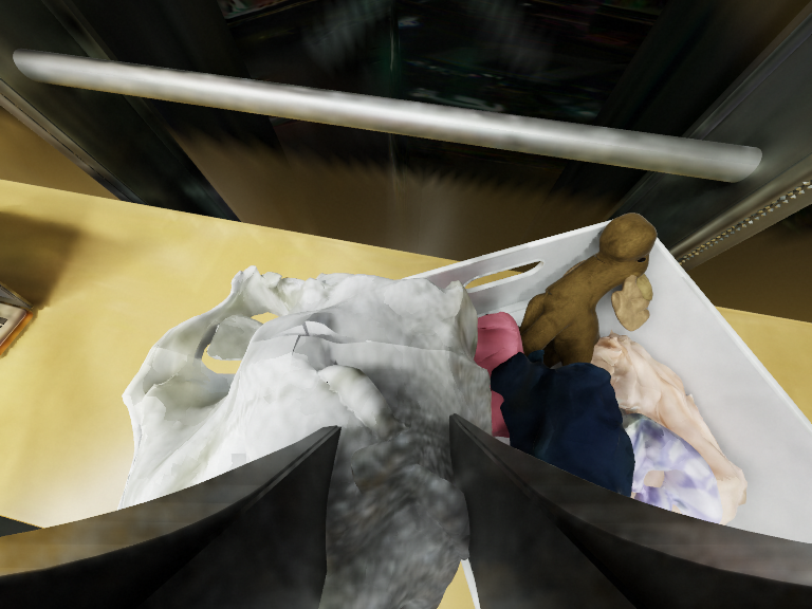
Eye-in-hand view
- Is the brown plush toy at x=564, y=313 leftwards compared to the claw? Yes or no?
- No.
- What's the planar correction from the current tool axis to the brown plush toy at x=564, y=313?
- 18.0 cm right, 7.7 cm down.
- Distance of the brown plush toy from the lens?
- 31.2 cm.
